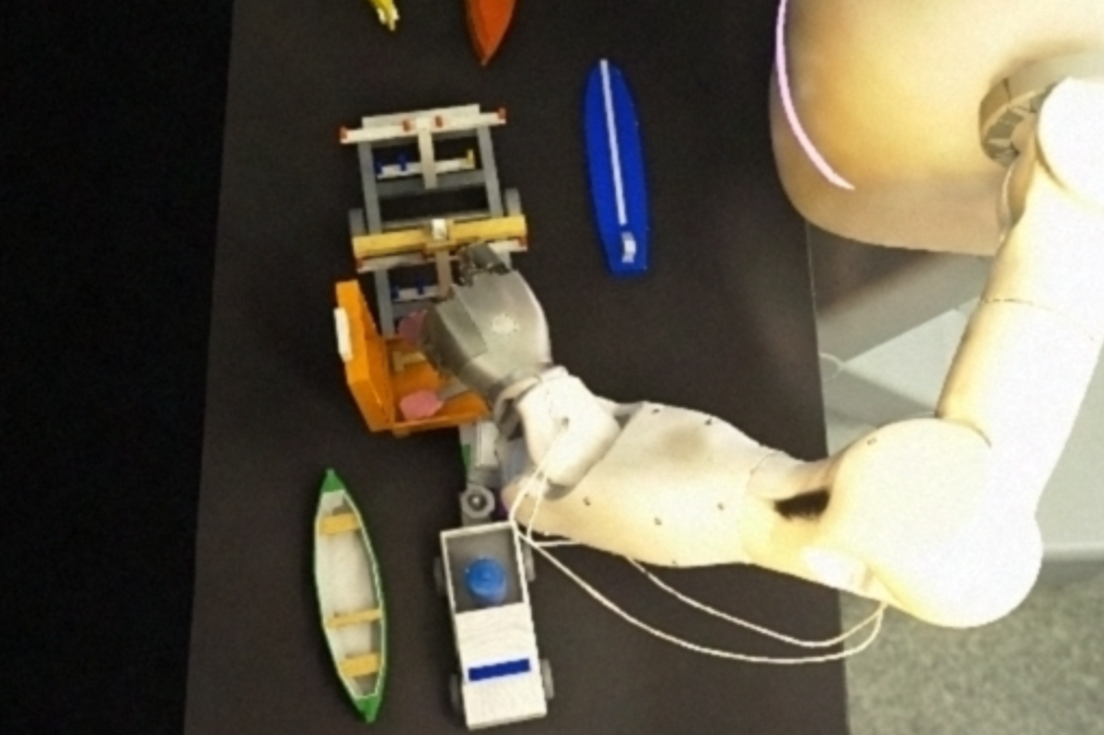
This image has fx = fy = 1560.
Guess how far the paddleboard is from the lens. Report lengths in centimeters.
159 centimeters
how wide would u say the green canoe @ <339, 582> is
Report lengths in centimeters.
6 centimeters
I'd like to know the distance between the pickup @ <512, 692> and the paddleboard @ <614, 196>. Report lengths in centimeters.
51 centimeters
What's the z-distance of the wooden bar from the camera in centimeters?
136 centimeters
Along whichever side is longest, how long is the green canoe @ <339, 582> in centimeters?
23 centimeters
